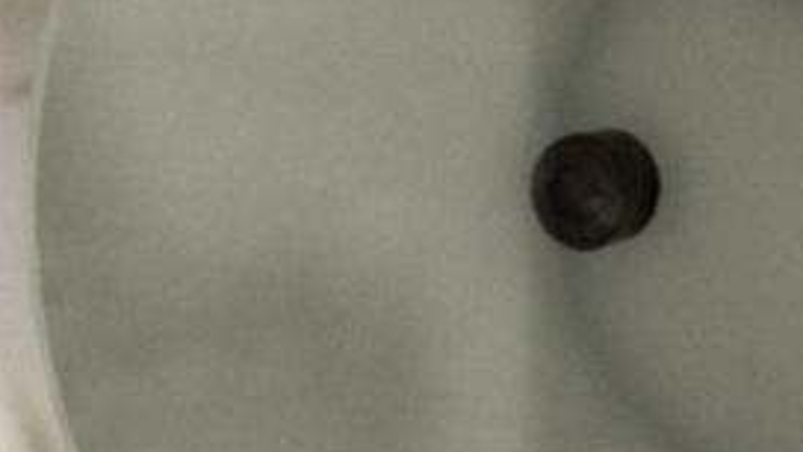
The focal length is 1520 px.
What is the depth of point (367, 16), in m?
0.189
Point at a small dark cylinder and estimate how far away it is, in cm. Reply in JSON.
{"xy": [612, 205], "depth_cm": 21.2}
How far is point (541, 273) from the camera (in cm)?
22.9
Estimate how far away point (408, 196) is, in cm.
21.0
